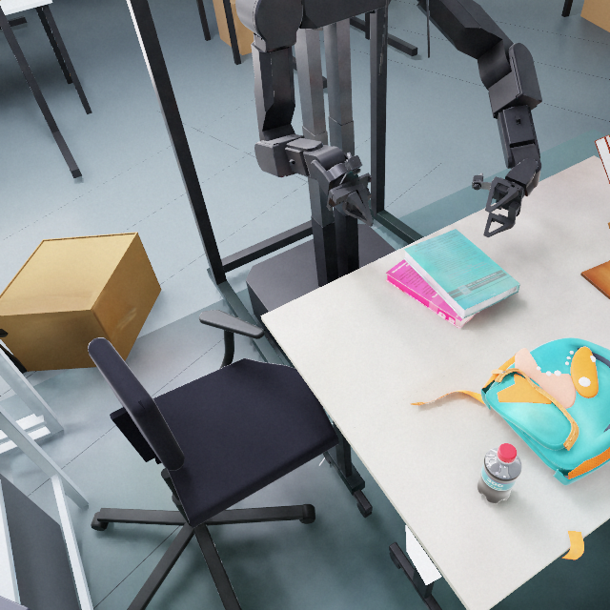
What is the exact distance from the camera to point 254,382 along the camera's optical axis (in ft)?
5.107

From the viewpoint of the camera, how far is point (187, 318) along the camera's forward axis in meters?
2.418

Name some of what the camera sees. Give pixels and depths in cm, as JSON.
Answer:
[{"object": "pink book", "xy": [399, 279], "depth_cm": 136.4}, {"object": "teal book", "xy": [433, 257], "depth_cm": 136.1}]

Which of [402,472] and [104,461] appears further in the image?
[104,461]

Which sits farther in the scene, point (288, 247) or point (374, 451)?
point (288, 247)

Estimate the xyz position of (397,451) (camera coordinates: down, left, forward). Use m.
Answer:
(0.295, -0.187, 1.082)

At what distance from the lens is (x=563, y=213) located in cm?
151.9

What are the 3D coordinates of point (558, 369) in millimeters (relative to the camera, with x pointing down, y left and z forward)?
(125, -490, 1040)

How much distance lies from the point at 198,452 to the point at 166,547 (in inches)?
21.10

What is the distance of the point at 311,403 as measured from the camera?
1491 mm

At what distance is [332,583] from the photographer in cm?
162.2

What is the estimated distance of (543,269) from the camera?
1382mm

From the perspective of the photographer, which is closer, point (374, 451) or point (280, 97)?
point (374, 451)

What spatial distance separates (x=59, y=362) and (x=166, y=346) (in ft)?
1.445

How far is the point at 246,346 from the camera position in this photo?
227.7 centimetres

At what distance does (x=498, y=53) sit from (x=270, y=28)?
0.620m

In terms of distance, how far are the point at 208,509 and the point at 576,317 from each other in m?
1.000

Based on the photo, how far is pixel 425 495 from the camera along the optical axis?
1.017m
